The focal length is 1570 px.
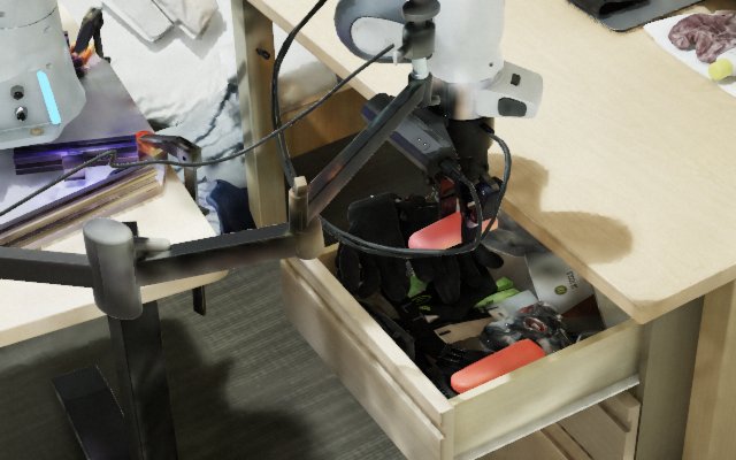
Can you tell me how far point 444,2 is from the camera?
5.295ft

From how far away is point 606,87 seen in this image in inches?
81.67

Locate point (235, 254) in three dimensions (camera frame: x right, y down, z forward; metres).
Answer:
(-0.121, 0.023, 1.438)

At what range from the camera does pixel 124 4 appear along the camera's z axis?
120.88 inches

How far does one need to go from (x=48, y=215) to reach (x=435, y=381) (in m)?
0.505

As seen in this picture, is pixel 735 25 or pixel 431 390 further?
pixel 735 25

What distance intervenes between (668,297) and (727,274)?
0.291 feet

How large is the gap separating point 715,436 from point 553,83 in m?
0.505

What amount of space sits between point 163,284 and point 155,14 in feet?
4.571

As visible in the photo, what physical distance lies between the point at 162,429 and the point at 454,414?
505 mm

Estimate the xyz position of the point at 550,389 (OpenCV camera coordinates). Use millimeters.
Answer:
(217, 190, 1876)

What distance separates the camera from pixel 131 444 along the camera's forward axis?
220.4 centimetres

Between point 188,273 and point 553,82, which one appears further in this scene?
point 553,82

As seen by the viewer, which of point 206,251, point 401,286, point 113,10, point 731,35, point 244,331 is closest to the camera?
point 206,251

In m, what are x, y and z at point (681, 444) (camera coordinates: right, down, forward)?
(0.410, 0.281, 2.058)

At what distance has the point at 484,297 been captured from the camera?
2.031m

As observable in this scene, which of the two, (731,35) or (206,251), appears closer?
(206,251)

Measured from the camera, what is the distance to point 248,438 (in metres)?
2.645

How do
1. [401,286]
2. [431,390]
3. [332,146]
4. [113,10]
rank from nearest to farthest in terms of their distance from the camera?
[431,390], [401,286], [113,10], [332,146]

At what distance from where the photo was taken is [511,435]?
187.5 centimetres

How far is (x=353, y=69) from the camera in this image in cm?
212.6

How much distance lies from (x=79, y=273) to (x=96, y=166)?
0.498 m

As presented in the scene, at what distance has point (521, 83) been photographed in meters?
1.696
